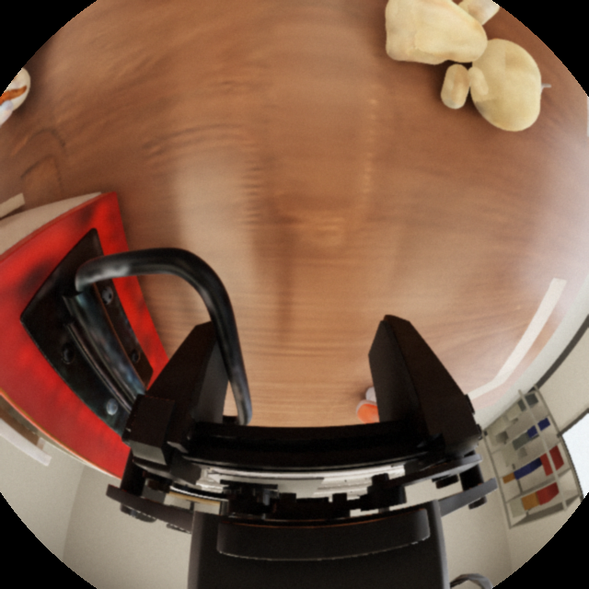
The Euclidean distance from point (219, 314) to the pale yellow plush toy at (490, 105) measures 11 cm.
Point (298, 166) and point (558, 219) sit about 16 cm from each other.
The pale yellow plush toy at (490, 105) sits 5 cm from the camera.
